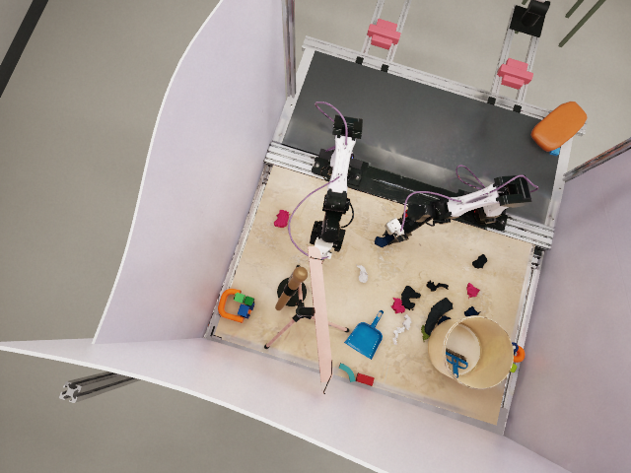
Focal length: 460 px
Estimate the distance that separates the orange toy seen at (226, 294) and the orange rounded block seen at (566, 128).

5 feet.

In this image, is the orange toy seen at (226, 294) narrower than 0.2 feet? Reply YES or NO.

NO.

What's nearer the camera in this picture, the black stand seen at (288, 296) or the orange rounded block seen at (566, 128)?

The black stand.

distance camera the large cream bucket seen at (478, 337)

6 feet.

